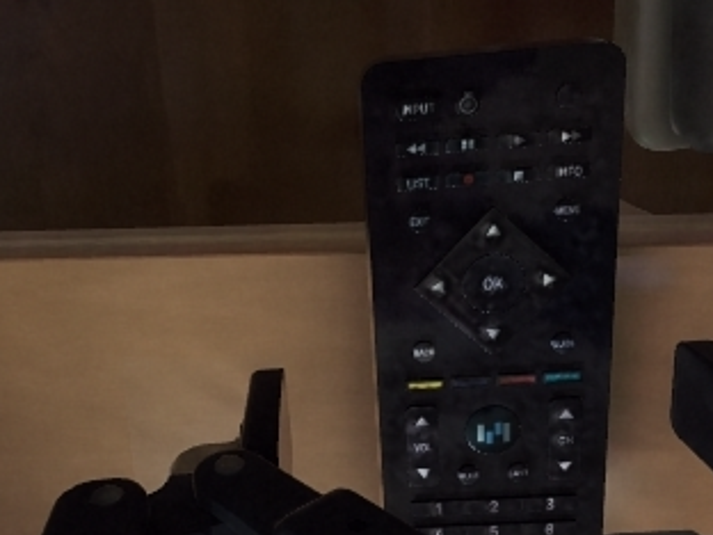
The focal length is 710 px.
sensor-to-black remote located at column 485, row 353 distance (mm) = 171
real distance the surface at column 167, row 282 to the black remote located at column 485, row 353 (mm) = 85
the surface at column 412, row 451 → the surface at column 117, row 124 length (mm) = 821
the surface at column 117, row 124 z-depth (mm) = 895
